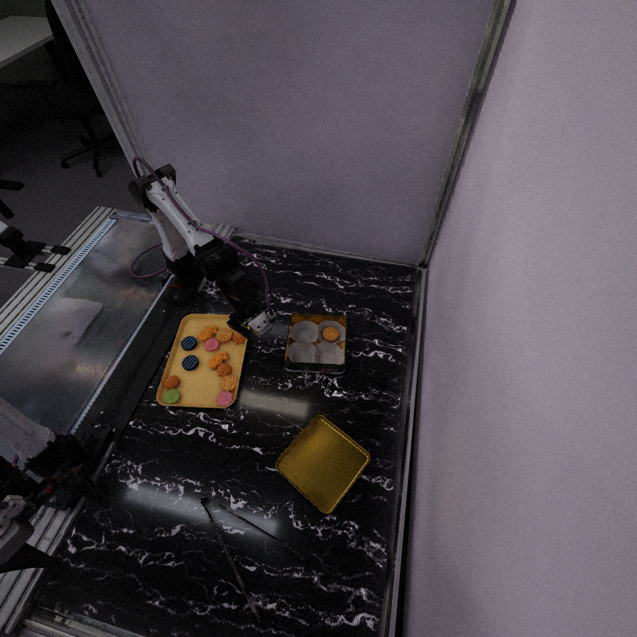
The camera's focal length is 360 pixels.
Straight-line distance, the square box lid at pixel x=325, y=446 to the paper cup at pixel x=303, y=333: 0.349 m.
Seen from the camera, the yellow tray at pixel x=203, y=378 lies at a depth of 1.018 m.
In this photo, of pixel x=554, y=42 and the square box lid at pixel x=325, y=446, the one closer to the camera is pixel x=554, y=42.
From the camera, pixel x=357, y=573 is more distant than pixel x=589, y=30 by 0.369 m.
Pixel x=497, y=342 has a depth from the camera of 0.497 m.
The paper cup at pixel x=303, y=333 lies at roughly 1.103 m from the camera.
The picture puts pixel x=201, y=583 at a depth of 0.746 m.
